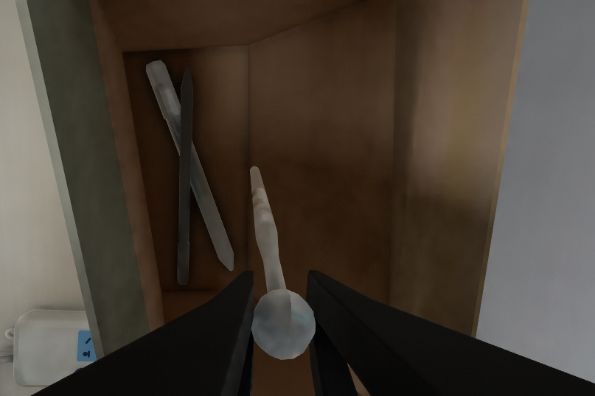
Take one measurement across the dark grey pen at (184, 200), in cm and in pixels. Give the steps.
Physical size ≈ 19.8 cm
Edge pixels: (183, 284), (187, 67)
Apparent size = √((187 - 183)² + (284 - 67)²) = 217 px
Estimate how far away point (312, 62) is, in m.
0.221
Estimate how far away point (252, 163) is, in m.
0.366
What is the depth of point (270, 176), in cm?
32.1
